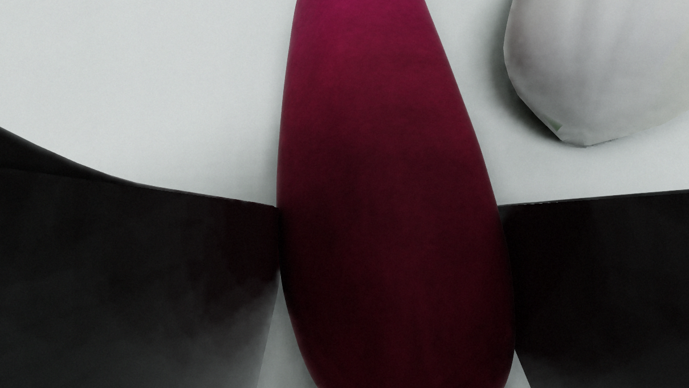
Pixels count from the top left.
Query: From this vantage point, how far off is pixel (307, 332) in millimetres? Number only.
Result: 79
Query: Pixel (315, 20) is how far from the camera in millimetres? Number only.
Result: 92
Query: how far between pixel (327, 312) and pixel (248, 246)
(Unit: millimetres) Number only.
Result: 21
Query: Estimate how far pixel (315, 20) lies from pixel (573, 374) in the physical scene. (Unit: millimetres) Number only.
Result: 81
